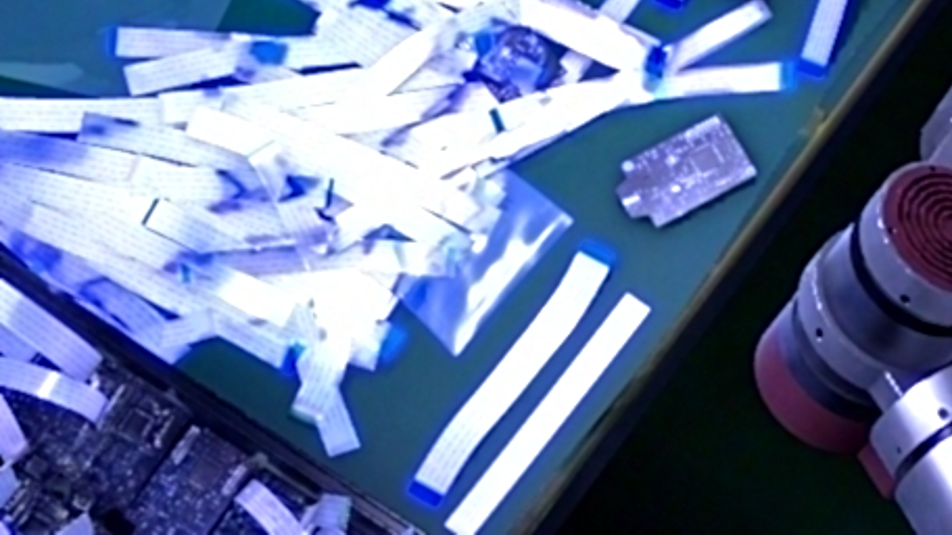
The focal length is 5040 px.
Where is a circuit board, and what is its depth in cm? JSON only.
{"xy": [656, 178], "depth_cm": 273.0}
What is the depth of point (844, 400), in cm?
227.8
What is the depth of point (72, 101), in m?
2.732
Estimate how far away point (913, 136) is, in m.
3.665
